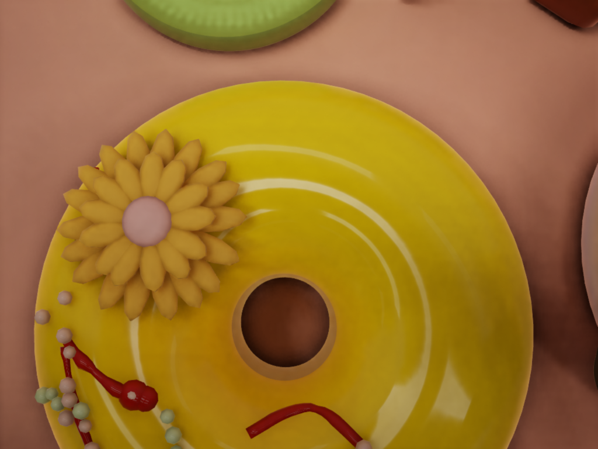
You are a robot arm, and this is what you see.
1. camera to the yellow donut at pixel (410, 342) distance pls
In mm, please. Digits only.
74
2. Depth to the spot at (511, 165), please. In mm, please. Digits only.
107
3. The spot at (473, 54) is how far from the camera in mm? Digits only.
108
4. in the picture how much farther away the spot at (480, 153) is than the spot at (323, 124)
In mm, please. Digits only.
31
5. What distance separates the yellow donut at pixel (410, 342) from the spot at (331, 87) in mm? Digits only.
34
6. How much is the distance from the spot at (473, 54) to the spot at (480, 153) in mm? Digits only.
17
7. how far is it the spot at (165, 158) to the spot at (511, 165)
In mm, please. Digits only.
61
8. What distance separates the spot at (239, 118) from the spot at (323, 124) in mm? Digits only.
10
